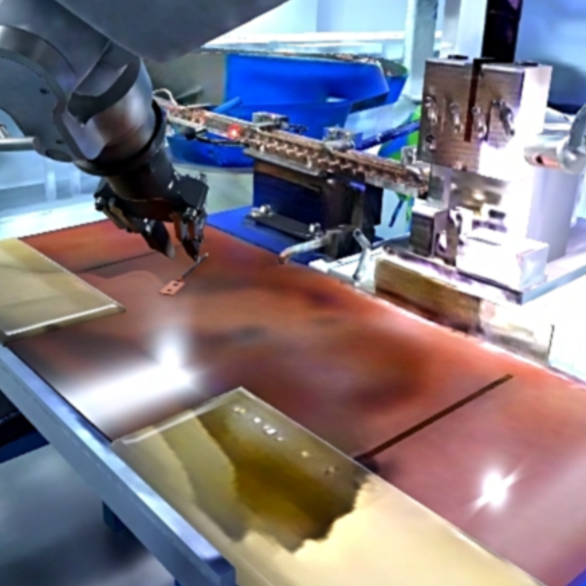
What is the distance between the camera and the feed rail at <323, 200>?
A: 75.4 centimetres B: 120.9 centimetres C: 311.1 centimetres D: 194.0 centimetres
A: 75.4 centimetres
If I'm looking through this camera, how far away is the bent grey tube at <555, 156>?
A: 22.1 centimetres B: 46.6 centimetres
B: 46.6 centimetres
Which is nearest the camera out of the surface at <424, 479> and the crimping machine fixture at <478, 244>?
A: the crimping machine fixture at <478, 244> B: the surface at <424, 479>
B: the surface at <424, 479>
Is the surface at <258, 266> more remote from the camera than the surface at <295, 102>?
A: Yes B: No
B: No
